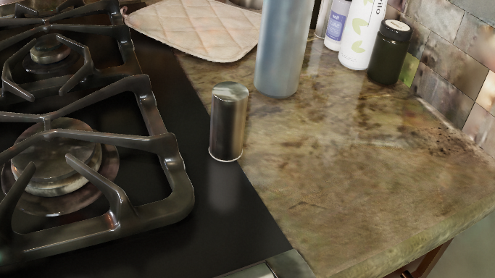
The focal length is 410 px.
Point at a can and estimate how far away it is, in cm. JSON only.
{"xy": [290, 26], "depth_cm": 43.7}
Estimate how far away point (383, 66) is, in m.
0.562
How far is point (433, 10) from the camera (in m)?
0.519
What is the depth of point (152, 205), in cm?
29.9
